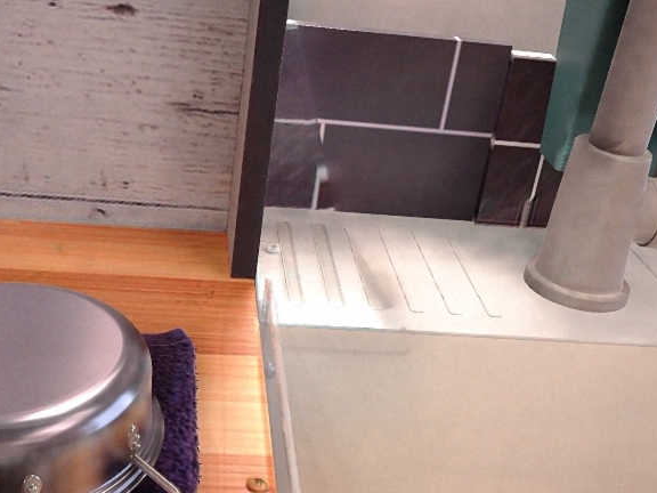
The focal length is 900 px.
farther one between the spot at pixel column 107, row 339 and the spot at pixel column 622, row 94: The spot at pixel column 622, row 94
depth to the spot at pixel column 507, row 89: 47cm
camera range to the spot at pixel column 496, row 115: 48cm
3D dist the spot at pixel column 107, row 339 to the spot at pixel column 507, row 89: 28cm
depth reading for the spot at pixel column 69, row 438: 24cm
